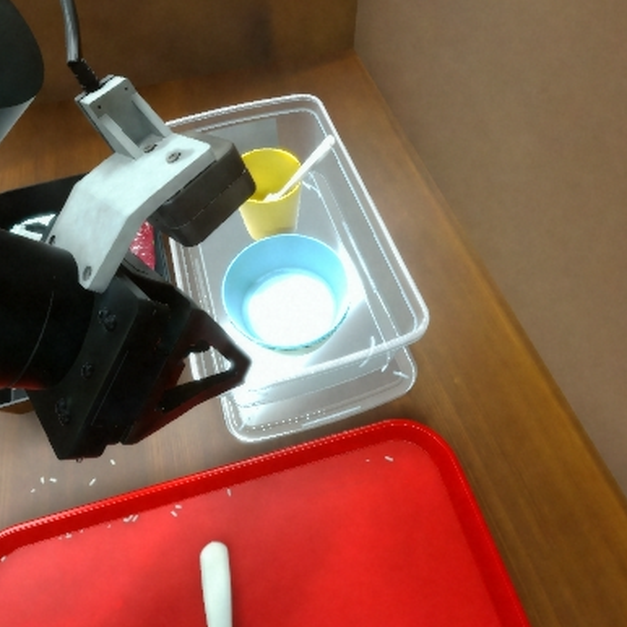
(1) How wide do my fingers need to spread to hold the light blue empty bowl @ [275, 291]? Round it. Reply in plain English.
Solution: That'd be about 0.12 metres.
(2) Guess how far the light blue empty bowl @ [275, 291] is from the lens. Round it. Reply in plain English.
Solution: 0.44 metres from the camera.
